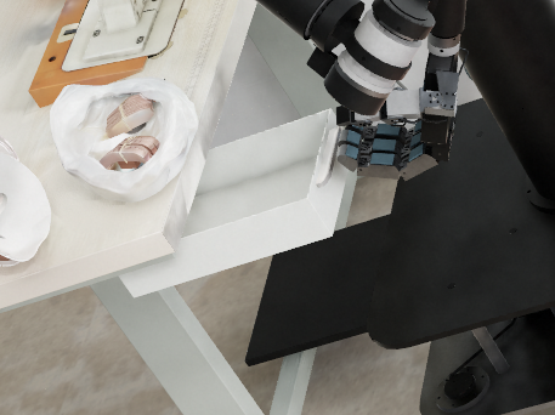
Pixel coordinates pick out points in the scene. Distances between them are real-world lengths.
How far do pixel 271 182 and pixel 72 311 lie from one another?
1477 mm

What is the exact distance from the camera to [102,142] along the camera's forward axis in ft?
11.260

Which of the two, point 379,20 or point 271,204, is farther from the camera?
point 271,204

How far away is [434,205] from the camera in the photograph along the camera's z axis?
3688mm

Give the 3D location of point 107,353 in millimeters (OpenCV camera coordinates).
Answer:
(-326, 281, 4625)

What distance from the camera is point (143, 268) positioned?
3.328 metres

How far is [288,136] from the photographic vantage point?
3389mm

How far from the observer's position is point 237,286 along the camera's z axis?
4.574 m

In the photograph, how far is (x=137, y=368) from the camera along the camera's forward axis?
4532 millimetres

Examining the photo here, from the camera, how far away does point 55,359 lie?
4.704 meters

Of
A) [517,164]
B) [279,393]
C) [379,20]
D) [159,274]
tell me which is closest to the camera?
[379,20]

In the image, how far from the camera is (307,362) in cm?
411.4

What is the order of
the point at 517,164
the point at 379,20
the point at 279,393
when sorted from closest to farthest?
1. the point at 379,20
2. the point at 517,164
3. the point at 279,393

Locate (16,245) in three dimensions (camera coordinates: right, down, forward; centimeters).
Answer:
(-36.4, 5.3, 335.6)

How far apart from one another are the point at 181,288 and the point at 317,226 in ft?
4.833

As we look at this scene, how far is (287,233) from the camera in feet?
10.636

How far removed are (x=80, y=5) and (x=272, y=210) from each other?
772mm

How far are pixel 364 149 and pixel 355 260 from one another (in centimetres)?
98.0

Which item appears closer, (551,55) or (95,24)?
(551,55)

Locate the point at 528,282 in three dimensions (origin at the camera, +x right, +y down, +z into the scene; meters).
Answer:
(0.355, 0.106, 3.416)

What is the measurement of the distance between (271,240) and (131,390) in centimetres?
129.2

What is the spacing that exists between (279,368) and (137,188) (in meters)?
1.061

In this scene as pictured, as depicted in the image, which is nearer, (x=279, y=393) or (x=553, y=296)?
(x=553, y=296)
